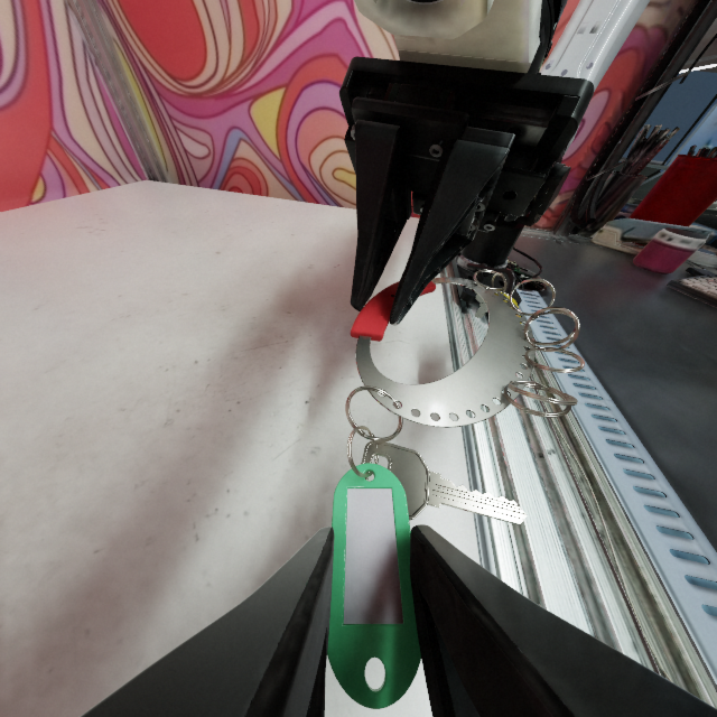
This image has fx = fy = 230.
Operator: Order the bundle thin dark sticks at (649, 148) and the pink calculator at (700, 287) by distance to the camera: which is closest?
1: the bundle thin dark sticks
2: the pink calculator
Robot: 2
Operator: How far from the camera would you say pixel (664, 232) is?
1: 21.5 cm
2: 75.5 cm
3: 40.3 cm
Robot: 3
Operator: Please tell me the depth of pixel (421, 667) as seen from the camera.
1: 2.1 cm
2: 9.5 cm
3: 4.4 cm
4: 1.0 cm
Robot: 2
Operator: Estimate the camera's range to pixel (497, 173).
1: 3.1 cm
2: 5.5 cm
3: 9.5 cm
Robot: 3
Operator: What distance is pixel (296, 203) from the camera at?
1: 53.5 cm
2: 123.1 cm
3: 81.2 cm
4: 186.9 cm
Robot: 1
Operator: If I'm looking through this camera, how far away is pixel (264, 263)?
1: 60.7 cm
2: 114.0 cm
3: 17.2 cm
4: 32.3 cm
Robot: 4
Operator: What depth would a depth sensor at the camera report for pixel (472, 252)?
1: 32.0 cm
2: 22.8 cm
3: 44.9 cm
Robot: 1
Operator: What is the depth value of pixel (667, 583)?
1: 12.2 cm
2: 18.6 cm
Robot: 1
